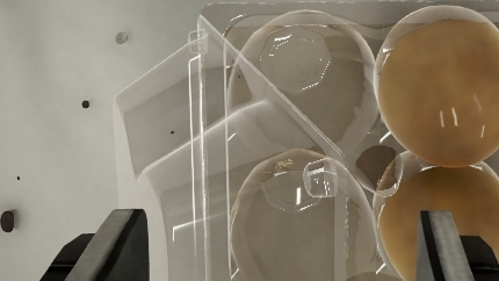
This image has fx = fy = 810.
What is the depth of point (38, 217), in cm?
29.8
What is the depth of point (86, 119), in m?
0.289
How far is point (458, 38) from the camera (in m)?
0.242
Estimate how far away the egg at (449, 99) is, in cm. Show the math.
Actual size ≈ 4.4 cm
Endpoints: (449, 20), (449, 166)
Size in pixels = 166 − 20 = 146 px
Depth = focal length × actual size / size in pixels = 810 × 4.4 / 146 = 24.4 cm
